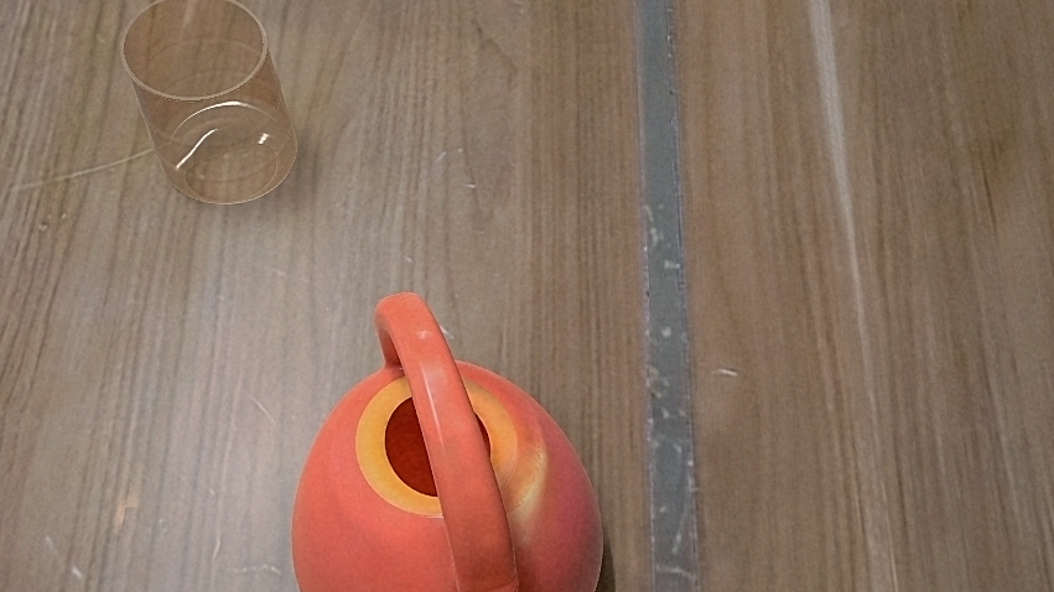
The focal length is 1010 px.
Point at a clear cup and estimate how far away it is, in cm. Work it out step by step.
Pixel: (192, 66)
Opposite edges: (143, 120), (278, 75)
Size in the image = sqrt((278 - 143)^2 + (120 - 75)^2) = 142 px
Physical size: about 6.1 cm
Depth = focal length * physical size / size in the image = 1010 * 6.1 / 142 = 43.4 cm
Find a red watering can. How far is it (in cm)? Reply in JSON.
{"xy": [425, 590], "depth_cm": 33.3}
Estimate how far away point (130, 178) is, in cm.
48.3
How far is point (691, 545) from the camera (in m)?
0.442
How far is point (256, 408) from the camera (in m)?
0.443
